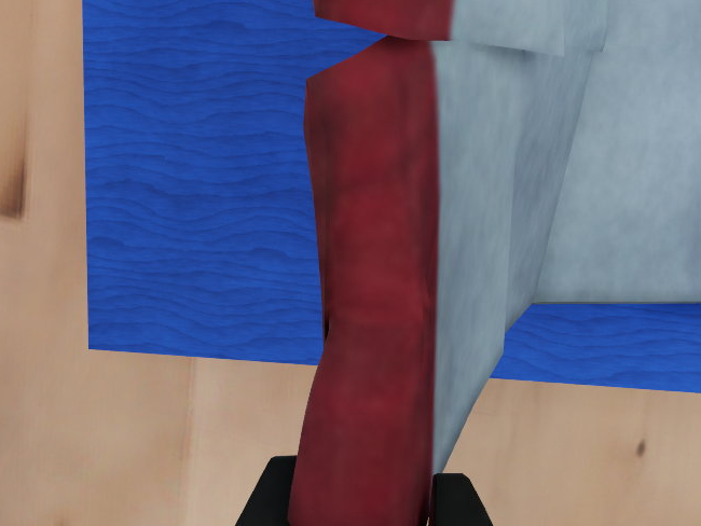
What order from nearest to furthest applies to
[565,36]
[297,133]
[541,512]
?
[565,36] < [297,133] < [541,512]

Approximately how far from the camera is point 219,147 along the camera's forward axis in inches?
14.29

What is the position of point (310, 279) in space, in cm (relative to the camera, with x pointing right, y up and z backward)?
(-1.4, -0.6, -35.9)

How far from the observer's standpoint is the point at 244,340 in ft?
1.213

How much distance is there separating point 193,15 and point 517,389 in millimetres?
201

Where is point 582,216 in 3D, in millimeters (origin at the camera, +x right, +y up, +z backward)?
(63, 13, -272)

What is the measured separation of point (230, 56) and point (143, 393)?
18.8 cm

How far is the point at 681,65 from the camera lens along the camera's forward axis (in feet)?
0.920

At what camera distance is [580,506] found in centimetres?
42.6

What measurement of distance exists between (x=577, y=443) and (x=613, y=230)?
0.550ft

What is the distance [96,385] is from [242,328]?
0.145 m

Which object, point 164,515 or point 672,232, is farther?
point 164,515

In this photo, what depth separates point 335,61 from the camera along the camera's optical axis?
13.65 inches

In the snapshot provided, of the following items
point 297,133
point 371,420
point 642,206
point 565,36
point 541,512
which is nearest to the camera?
point 371,420

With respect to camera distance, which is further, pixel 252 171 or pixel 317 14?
pixel 252 171

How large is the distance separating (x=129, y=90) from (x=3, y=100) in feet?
0.454

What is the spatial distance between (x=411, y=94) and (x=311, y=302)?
243 millimetres

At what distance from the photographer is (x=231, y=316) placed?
37.0 cm

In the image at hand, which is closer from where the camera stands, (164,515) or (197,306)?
(197,306)

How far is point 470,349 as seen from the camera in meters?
0.180

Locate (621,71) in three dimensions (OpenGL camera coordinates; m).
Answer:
(0.073, 0.051, -0.268)

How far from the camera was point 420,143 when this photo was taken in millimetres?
122

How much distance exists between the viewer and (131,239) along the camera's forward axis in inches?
14.87
